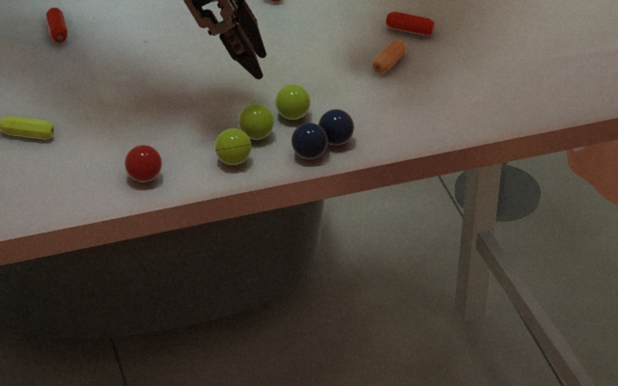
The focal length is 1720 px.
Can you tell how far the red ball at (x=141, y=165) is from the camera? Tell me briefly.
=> About 1.59 meters from the camera.
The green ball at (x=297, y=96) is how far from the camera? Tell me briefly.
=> Approximately 1.67 meters.
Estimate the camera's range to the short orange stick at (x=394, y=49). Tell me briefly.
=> Estimated at 1.76 meters.
